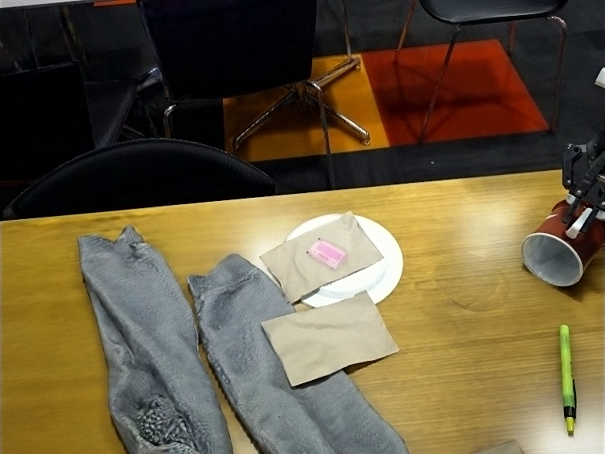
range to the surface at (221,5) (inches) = 57.4
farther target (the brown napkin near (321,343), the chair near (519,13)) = chair
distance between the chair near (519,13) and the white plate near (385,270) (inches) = 56.9
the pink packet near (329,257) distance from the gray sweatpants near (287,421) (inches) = 10.5
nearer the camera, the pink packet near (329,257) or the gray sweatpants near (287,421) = gray sweatpants
